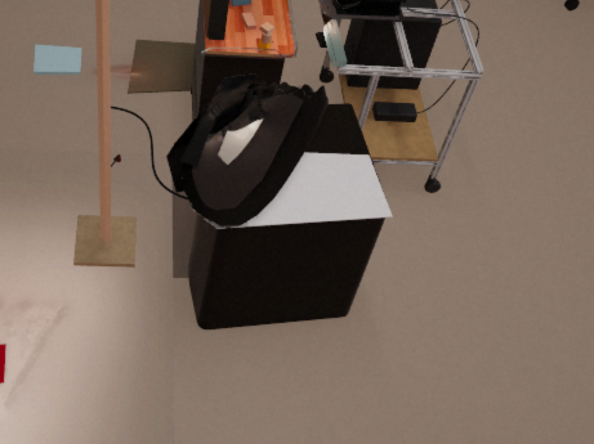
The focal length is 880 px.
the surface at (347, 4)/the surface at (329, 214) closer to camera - The surface at (329, 214).
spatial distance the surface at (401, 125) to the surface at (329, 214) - 0.8 m.
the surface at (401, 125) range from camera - 2.9 m.
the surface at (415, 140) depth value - 2.9 m.
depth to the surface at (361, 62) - 2.9 m.
